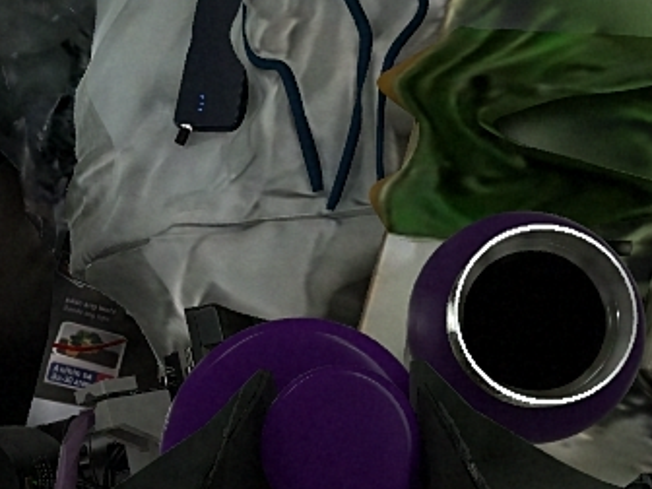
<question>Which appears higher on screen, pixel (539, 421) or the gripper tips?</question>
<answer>The gripper tips.</answer>
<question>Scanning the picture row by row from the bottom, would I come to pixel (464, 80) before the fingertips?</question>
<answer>No.</answer>
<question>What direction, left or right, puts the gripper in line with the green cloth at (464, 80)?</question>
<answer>Right!</answer>
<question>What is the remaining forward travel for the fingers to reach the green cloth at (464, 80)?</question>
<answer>Approximately 37.4 centimeters.</answer>
